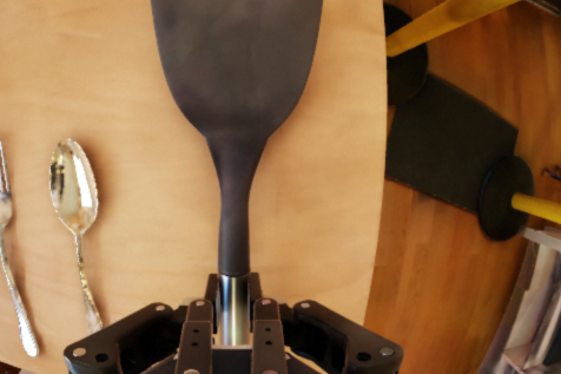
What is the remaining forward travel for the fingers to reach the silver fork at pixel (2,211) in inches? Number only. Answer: 1.0
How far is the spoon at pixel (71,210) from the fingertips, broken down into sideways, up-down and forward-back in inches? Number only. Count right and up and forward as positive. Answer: (-4.7, 1.6, 1.0)
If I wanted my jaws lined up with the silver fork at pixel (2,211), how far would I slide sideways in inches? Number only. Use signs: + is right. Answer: -7.5
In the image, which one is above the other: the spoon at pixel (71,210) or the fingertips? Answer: the spoon at pixel (71,210)
